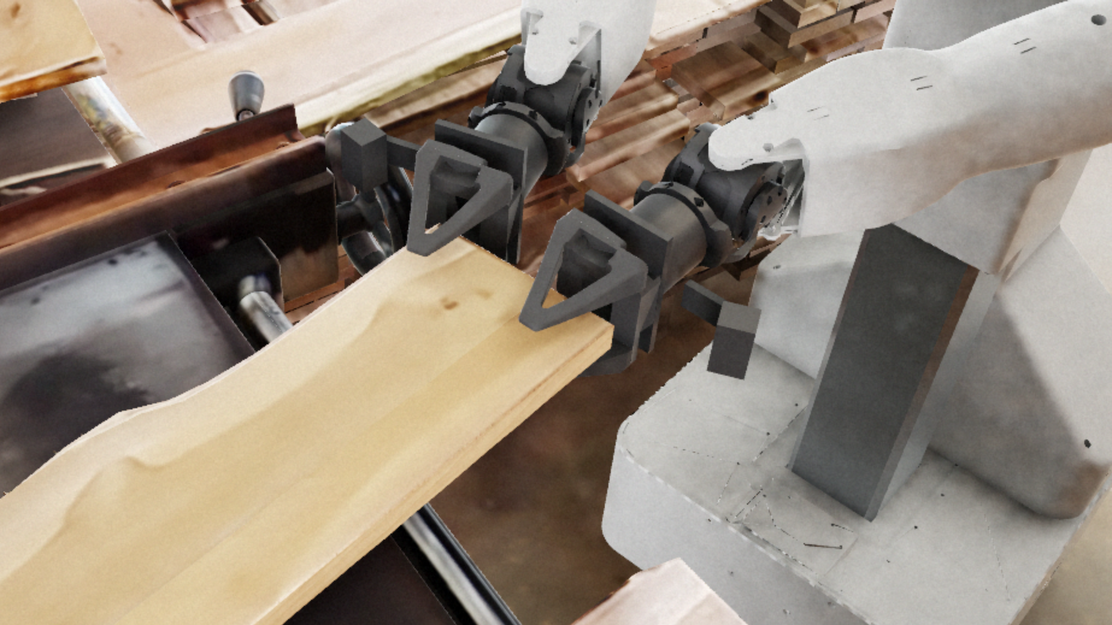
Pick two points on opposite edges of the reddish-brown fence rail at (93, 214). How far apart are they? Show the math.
Physical size ≈ 5.5 cm
Opposite edges: (80, 178), (107, 251)
Size in pixels = √((107 − 80)² + (251 − 178)²) = 78 px
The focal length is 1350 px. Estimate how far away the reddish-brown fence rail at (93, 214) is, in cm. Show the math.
Distance from the camera = focal length × physical size ÷ size in pixels = 1350 × 5.5 ÷ 78 = 95.2 cm
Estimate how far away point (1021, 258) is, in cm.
155.5
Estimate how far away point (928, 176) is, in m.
0.926
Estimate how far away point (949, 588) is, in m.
1.542
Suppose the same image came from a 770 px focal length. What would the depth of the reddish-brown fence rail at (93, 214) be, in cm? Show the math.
Distance from the camera = focal length × physical size ÷ size in pixels = 770 × 5.5 ÷ 78 = 54.3 cm
